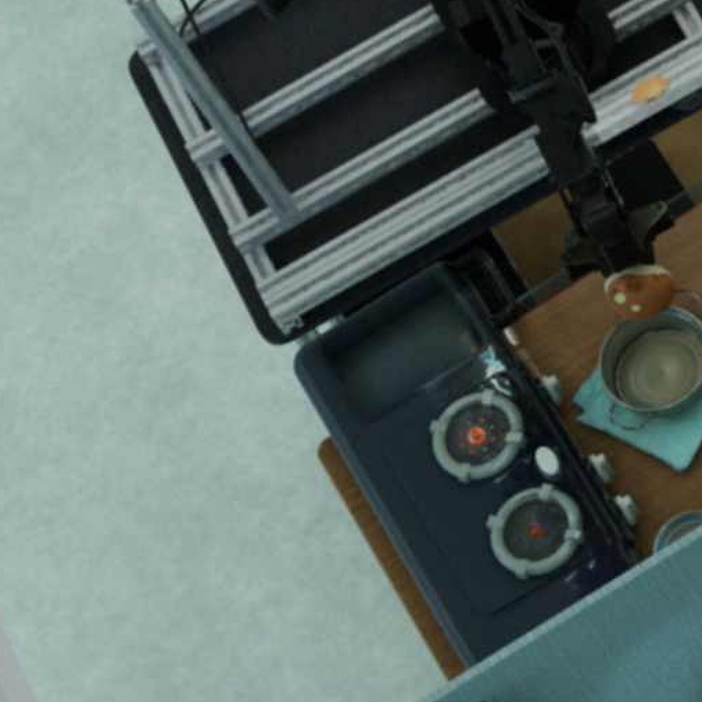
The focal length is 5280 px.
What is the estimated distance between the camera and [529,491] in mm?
4452

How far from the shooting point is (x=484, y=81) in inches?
185.19

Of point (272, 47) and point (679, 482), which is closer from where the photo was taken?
point (679, 482)

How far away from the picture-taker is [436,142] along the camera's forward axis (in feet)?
15.479

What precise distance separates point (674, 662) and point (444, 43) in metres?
0.750

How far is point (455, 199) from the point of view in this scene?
4.669 metres

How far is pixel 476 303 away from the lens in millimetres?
4568

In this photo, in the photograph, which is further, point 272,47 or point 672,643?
point 272,47

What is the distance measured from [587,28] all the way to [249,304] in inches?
15.43

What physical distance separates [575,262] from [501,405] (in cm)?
14.9

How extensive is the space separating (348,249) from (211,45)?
30.2cm

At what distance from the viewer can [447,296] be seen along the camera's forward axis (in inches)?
181.58

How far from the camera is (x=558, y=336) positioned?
4.577 metres

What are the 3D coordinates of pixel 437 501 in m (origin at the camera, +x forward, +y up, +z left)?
(4.486, -0.128, -0.074)

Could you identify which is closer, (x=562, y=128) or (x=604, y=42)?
(x=562, y=128)

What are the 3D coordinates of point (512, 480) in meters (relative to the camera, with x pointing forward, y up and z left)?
(4.472, -0.110, -0.137)

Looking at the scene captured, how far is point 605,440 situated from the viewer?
4516mm
